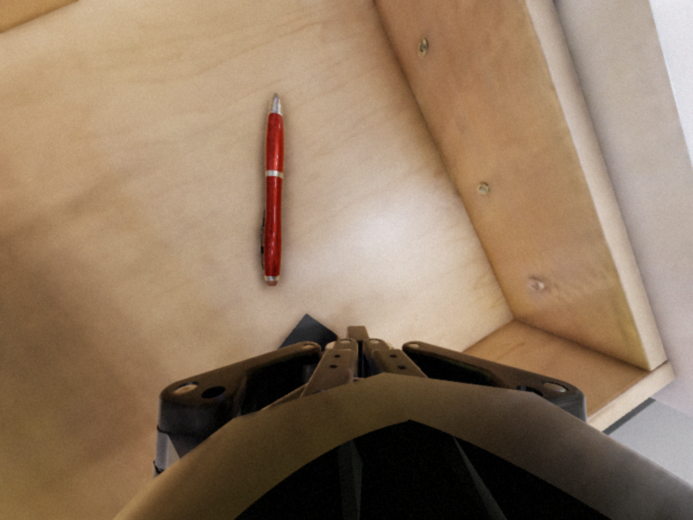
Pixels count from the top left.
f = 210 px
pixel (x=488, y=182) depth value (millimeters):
146
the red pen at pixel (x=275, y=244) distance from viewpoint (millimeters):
149
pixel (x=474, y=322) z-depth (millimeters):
192
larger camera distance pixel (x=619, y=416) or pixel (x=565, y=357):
pixel (x=565, y=357)
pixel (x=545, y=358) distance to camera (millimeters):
151
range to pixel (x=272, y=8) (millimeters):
146
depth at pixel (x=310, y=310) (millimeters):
169
